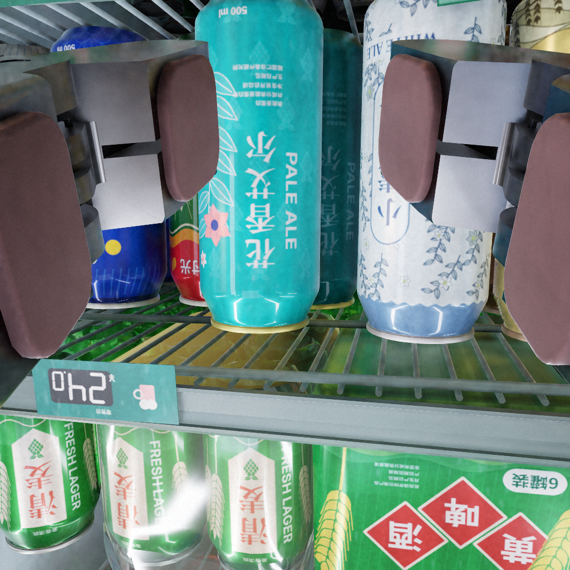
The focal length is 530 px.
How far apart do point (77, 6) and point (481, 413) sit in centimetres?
48.8

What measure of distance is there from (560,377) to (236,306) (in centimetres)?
18.0

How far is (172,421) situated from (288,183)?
5.22 inches

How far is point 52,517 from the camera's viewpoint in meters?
0.325

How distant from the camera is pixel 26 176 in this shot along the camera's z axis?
64mm

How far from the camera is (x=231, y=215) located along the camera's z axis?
259mm

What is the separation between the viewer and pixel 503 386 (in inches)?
10.05

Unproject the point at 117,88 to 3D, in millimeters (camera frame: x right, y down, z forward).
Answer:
(-32, -37, 101)

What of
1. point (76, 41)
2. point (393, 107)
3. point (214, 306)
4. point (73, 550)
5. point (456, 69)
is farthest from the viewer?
point (73, 550)

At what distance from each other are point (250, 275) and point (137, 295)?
0.108 m

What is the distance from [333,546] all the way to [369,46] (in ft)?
0.834

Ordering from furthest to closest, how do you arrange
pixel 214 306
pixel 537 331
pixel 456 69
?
1. pixel 214 306
2. pixel 456 69
3. pixel 537 331

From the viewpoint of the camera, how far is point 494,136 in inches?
4.03

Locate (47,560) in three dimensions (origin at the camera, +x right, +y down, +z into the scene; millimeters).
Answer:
(-204, 236, 456)

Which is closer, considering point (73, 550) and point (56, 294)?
point (56, 294)

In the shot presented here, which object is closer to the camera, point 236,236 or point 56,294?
point 56,294

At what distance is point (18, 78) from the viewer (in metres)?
0.072

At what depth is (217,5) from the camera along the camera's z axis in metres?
0.247

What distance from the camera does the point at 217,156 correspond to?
5.49 inches

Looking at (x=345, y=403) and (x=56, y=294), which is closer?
(x=56, y=294)

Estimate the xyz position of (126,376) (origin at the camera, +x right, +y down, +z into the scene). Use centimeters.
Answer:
(-8.0, 4.6, 26.9)

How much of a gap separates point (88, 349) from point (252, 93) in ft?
0.670

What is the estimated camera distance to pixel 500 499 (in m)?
0.257
